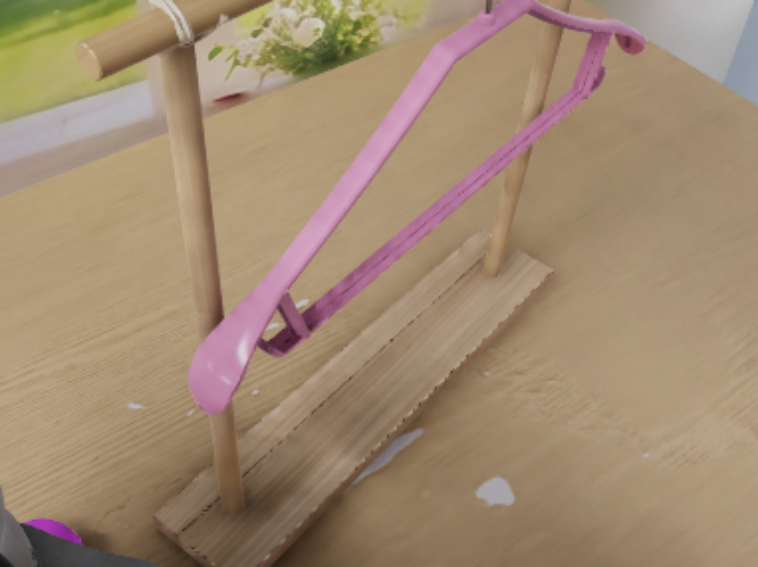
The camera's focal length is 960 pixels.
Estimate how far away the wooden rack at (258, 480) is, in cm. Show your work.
Real span ≈ 31.3 cm
Edges: (182, 546), (513, 216)
Span in pixels = √((513 - 182)² + (546 - 216)²) = 467 px
Depth = focal length × real span / span in pixels = 960 × 31.3 / 467 = 64.3 cm
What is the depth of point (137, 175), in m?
0.791
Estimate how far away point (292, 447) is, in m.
0.613
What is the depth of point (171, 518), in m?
0.569
